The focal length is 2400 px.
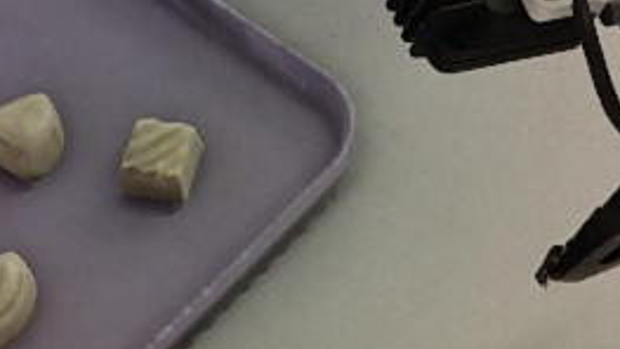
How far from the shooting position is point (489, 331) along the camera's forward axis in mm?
837

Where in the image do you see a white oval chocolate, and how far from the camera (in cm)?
[1, 279], 84.5 cm

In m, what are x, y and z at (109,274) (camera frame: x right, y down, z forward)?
(-0.072, 0.036, 0.859)

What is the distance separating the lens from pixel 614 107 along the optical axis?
60.9 cm

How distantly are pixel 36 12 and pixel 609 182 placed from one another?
23.3 cm

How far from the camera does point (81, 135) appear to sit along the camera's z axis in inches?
35.26

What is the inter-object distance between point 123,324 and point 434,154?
132 millimetres

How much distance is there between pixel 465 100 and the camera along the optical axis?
0.895 meters

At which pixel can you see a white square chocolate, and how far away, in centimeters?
(149, 166), 86.8 centimeters

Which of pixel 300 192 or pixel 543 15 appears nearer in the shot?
pixel 543 15

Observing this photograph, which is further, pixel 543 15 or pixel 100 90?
pixel 100 90

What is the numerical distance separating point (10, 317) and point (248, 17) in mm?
163

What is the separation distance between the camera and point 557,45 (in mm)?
638

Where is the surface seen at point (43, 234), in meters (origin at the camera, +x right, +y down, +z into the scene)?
(-0.097, 0.022, 0.871)

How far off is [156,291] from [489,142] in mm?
135

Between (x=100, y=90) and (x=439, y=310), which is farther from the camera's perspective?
(x=100, y=90)

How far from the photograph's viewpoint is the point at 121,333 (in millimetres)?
844

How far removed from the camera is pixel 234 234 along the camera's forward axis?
2.838 feet

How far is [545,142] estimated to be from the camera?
2.892 ft

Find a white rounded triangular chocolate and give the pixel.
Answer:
(8, 142)
